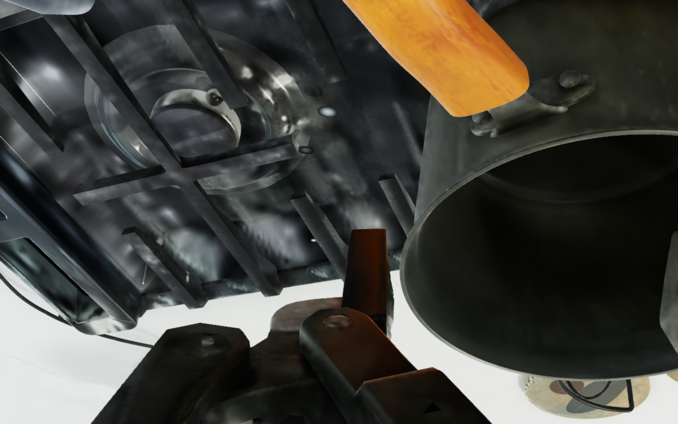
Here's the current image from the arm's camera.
Q: What direction, left or right, puts the gripper in line with the black stove grate at pixel [268, 273]? Reply in plain English.
A: To grasp the black stove grate at pixel [268, 273], the jaws have to slide left.
Q: Along the gripper's pointing direction, would the black stove grate at pixel [268, 273] lie beyond a 500 mm advance?
A: no
Q: In a straight line, how far is pixel [52, 24] from the fingertips in mm? Reply in plain English.
A: Pixel [52, 24] is located 314 mm from the end effector's fingertips.
Q: Find: distance between gripper tips and the black wire basket at pixel [583, 399]. (in mm) Reply in plain English.
A: The separation between the fingertips and the black wire basket at pixel [583, 399] measures 401 mm.
Q: you're the gripper. is pixel [88, 168] less than 1000 mm from your fingertips?
A: yes
